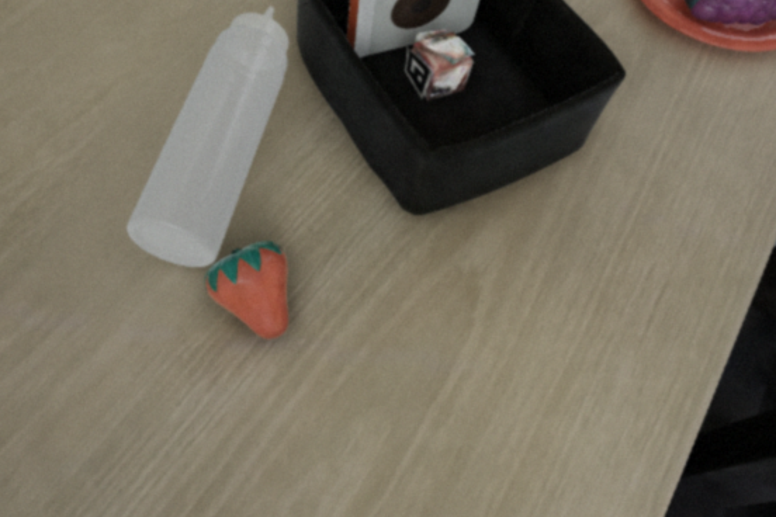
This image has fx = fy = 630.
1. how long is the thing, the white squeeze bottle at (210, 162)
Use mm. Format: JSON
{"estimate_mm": 152}
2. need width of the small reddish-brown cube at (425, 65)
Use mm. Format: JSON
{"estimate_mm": 45}
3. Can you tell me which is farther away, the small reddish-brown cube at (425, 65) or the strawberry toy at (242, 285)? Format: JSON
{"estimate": "small reddish-brown cube"}
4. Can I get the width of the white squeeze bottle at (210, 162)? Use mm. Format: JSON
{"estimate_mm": 50}
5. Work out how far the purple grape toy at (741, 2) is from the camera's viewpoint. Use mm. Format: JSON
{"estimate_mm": 431}
